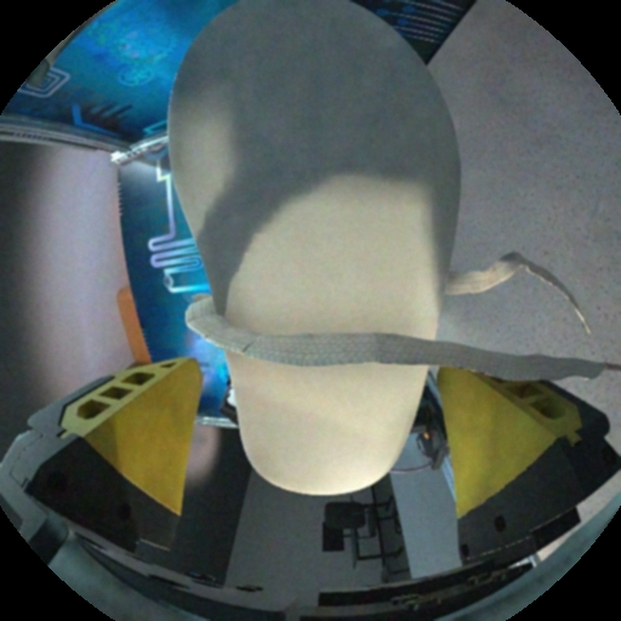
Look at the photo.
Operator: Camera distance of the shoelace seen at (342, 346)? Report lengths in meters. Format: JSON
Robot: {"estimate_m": 0.056}
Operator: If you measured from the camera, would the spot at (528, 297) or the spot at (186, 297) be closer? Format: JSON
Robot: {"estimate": "spot at (528, 297)"}
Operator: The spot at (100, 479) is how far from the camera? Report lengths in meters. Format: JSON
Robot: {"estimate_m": 0.037}
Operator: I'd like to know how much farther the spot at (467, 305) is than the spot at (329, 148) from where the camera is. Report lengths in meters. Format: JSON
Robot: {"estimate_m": 0.314}
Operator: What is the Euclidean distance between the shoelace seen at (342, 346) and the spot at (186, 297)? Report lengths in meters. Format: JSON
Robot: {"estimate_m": 0.807}
